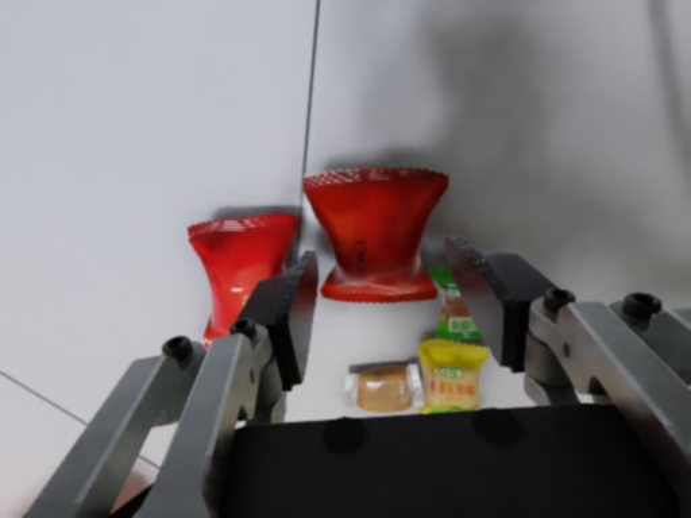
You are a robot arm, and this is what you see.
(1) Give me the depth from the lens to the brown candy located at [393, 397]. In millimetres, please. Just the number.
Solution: 159
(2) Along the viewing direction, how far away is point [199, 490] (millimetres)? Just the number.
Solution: 35
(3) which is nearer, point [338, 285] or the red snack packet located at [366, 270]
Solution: red snack packet located at [366, 270]
